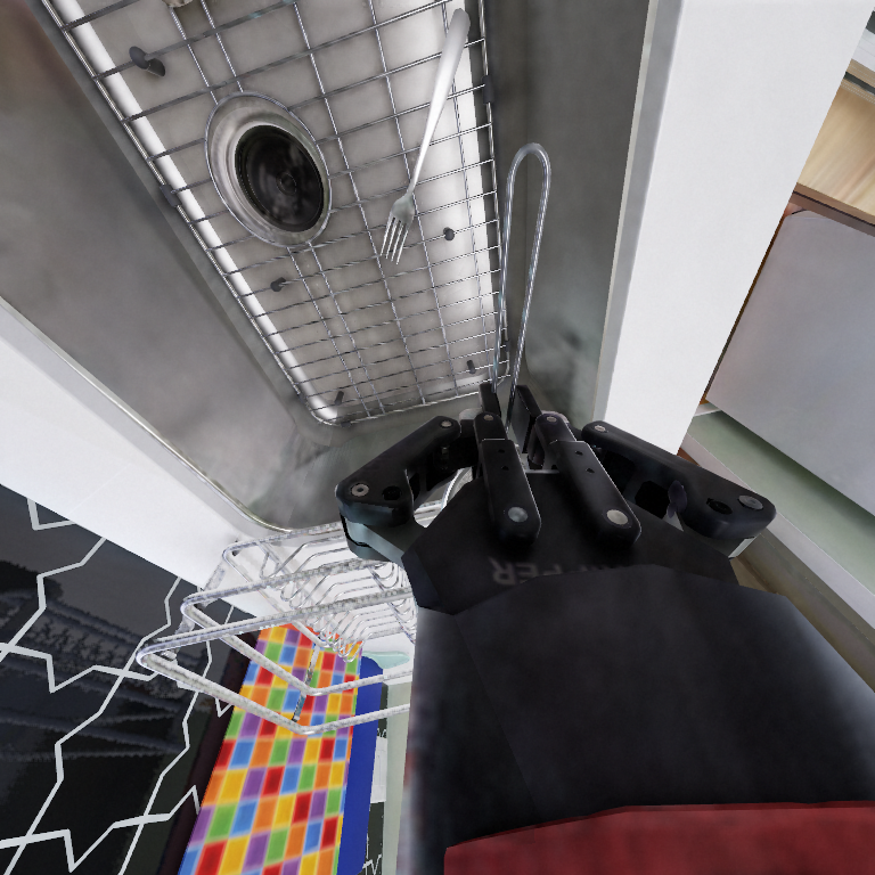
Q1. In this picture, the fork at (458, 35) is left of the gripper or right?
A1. Left

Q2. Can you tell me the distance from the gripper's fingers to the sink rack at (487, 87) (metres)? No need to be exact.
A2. 0.33 metres

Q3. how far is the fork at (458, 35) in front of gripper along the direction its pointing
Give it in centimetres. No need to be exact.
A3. 26 centimetres

